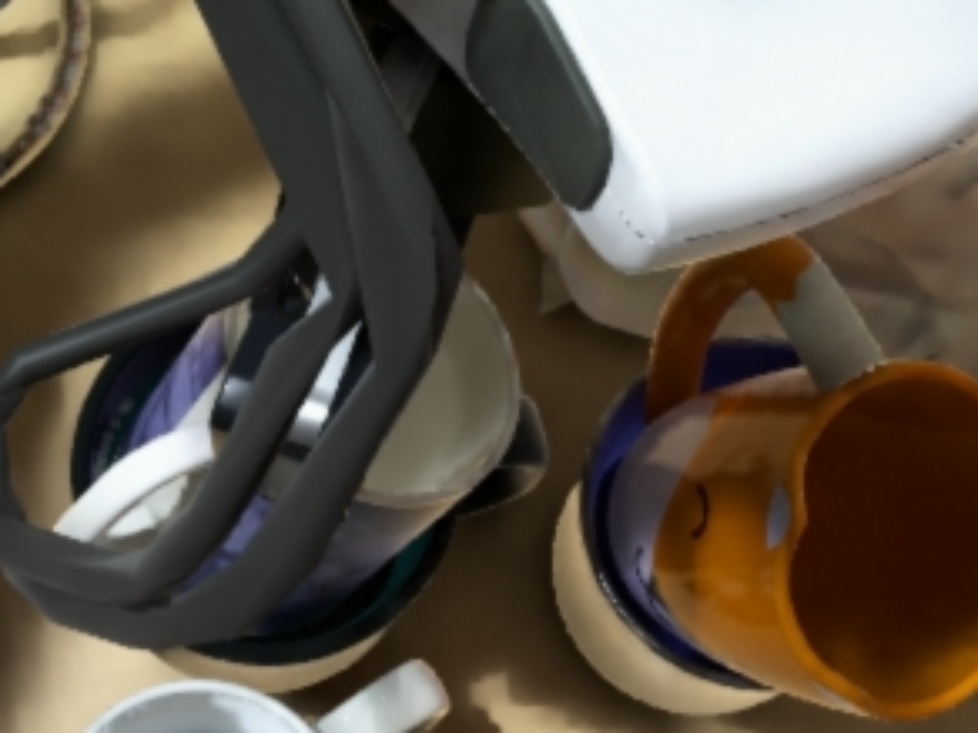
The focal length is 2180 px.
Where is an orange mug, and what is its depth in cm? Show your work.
Position in the image: (865, 510)
Edge pixels: (699, 648), (927, 362)
Size in pixels = sqrt((927 - 699)^2 + (648 - 362)^2) = 366 px
Real size: about 9.1 cm
Depth = focal length * real size / size in pixels = 2180 * 9.1 / 366 = 54.2 cm
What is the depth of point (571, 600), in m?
0.632
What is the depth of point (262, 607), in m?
0.171
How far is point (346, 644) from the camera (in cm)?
55.7
